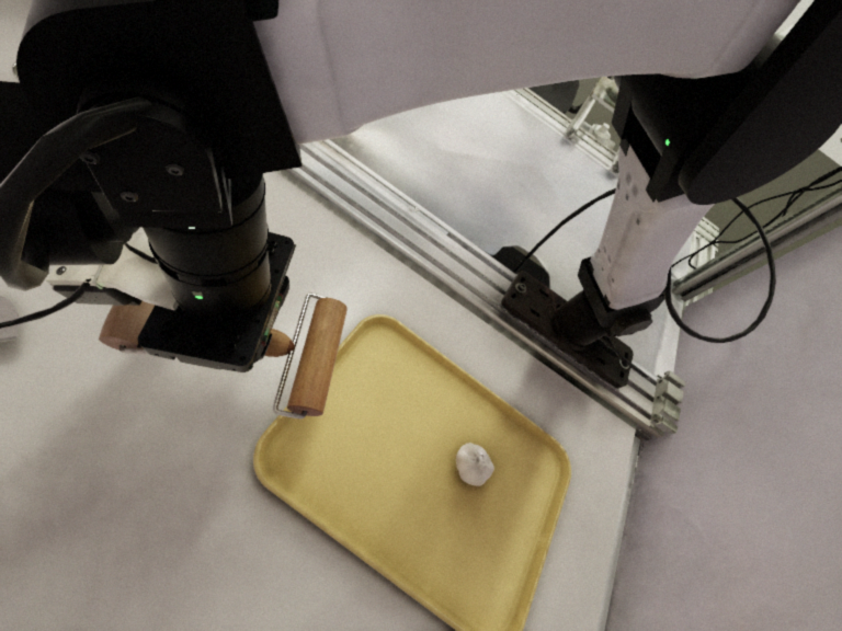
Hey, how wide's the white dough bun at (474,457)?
Somewhere near 37 mm.
